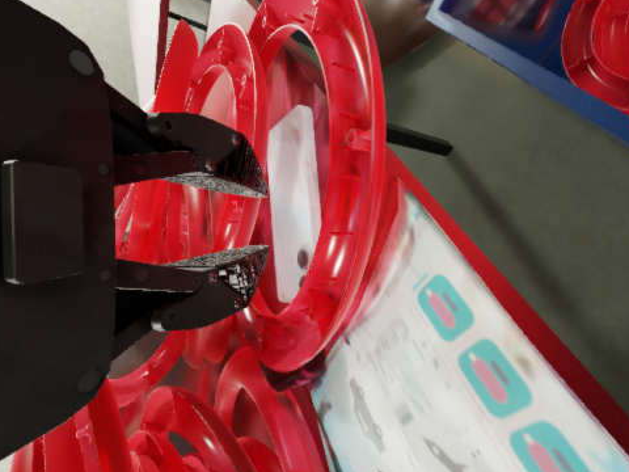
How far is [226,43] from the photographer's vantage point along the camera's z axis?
1.028 feet

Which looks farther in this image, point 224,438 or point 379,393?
point 224,438

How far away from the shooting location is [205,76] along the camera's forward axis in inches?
13.96

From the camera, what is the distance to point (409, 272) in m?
0.154

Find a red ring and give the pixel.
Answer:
[358, 93]

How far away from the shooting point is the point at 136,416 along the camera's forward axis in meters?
0.515

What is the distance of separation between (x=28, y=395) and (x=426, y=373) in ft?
0.472

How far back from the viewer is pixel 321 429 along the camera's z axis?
244 millimetres

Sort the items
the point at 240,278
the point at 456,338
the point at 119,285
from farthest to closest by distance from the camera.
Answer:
the point at 240,278 > the point at 456,338 > the point at 119,285

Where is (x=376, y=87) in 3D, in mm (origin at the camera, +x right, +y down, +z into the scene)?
(31, -67, 124)

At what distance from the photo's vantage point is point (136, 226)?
10.84 inches

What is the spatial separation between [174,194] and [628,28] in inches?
28.33

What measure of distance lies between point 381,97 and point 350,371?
0.177 m

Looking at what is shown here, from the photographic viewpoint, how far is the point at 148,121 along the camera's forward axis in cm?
10.8

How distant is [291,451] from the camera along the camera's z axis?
0.770ft

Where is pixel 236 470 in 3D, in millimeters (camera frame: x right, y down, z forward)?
(-43, 153, 214)

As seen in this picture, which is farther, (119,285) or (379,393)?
(379,393)

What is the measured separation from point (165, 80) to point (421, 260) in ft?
0.809
